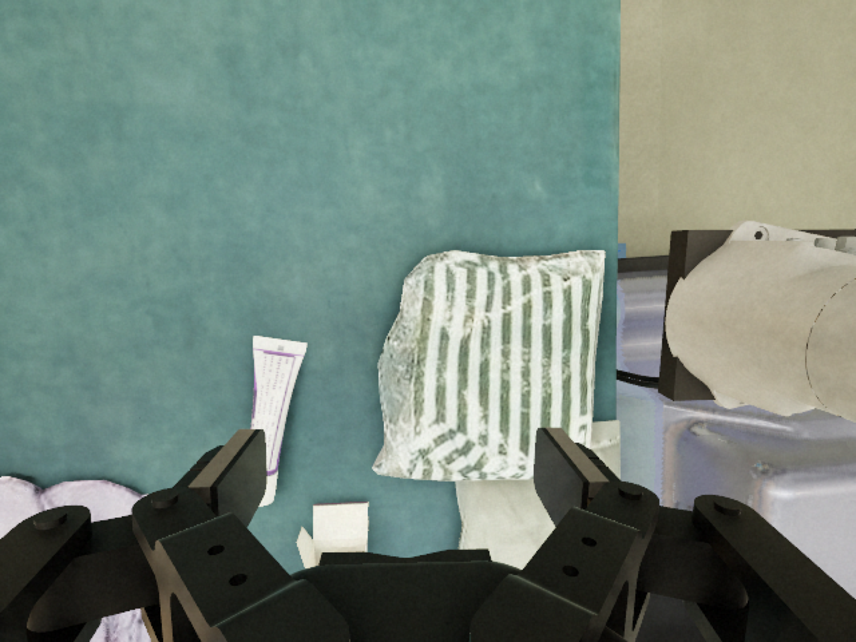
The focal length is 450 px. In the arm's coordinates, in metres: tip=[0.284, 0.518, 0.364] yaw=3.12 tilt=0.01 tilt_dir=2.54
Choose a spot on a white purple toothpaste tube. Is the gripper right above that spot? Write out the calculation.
White purple toothpaste tube: pixel (282, 359)
Where the gripper would land: (398, 315)
Gap right in the picture ≈ -0.113 m
Gap up in the picture ≈ -0.045 m
Picture right, in the arm's axes = (cos(yaw), sin(yaw)) = (cos(3.12), sin(3.12)) = (-1.000, 0.022)
Picture up, in the arm's axes = (-sin(yaw), cos(yaw)) = (-0.022, -1.000)
Move = gap right * picture right + gap up * picture up = -0.113 * (-1.000, 0.022) + (-0.045) * (-0.022, -1.000) = (0.114, 0.043) m
Target = tip + move = (0.284, 0.518) + (0.114, 0.043) = (0.398, 0.561) m
Length of the move = sqrt(0.114^2 + 0.043^2) = 0.122 m
Lined up (within 0.02 m)? 0.122 >= 0.02, so no
